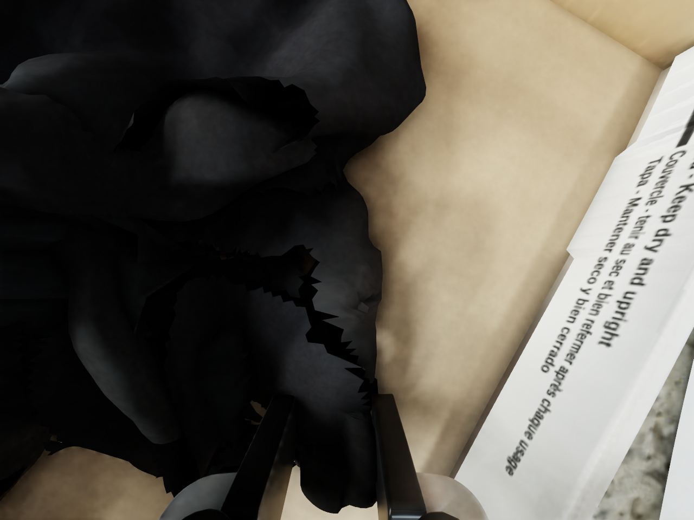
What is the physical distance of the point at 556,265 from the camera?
0.299ft

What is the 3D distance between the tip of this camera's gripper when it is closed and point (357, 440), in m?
0.017

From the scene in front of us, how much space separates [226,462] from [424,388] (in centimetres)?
7.1

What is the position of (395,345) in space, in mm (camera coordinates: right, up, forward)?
(18, -31, 89)

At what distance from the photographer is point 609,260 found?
2.97 inches

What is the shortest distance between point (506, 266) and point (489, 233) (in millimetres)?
14

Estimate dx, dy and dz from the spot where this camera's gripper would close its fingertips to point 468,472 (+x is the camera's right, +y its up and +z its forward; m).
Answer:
(0.046, -0.019, 0.002)

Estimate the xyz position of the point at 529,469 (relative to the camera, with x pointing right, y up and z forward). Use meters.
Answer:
(0.051, -0.058, 0.068)

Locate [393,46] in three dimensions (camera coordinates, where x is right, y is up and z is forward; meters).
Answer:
(0.013, 0.057, 0.066)

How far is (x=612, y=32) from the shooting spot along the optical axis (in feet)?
0.289

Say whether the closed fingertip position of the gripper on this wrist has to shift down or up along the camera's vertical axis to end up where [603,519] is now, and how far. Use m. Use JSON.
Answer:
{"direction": "down", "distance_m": 0.049}

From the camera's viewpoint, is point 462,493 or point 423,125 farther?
point 423,125

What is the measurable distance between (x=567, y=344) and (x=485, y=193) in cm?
5.5

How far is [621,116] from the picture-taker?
0.296 feet

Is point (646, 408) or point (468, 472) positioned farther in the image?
point (468, 472)

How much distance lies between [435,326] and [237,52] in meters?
0.103

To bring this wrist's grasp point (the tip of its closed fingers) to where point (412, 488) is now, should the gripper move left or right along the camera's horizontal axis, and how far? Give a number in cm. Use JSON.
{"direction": "right", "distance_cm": 1.7}

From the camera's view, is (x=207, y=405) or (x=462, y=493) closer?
(x=462, y=493)

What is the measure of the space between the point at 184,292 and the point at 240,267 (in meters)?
0.019

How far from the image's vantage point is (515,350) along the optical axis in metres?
0.092

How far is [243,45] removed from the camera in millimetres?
65

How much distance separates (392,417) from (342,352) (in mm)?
25

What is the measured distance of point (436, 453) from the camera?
9.2 cm

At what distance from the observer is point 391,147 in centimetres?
8.7

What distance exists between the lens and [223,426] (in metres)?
0.079
